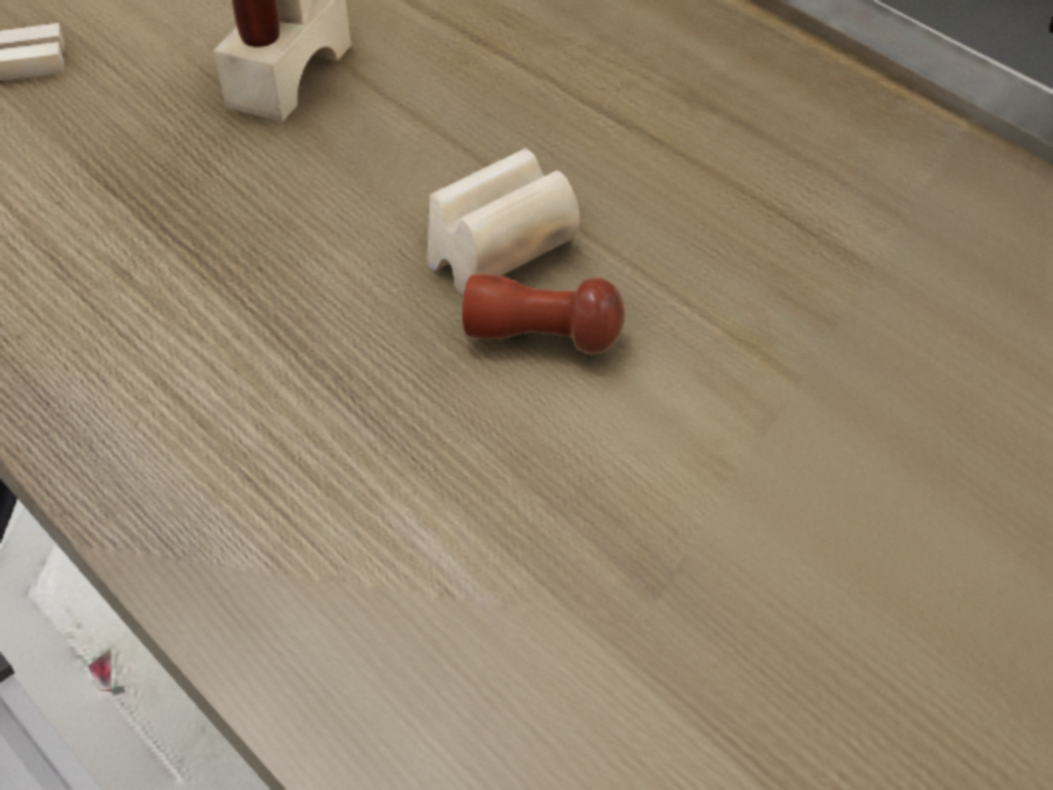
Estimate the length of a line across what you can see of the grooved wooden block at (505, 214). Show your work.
Physical size ≈ 6.1 cm
Opposite edges: (427, 254), (569, 183)
Size in the image = √((569 − 427)² + (254 − 183)²) = 159 px
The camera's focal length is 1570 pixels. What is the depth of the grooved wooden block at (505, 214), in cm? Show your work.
Distance from the camera = focal length × physical size ÷ size in the image = 1570 × 6.1 ÷ 159 = 60.2 cm
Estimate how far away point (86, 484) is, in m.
0.55
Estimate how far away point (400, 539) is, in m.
0.52
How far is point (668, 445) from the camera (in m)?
0.55
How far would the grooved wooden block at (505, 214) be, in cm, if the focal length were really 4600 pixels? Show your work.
Distance from the camera = focal length × physical size ÷ size in the image = 4600 × 6.1 ÷ 159 = 176.5 cm
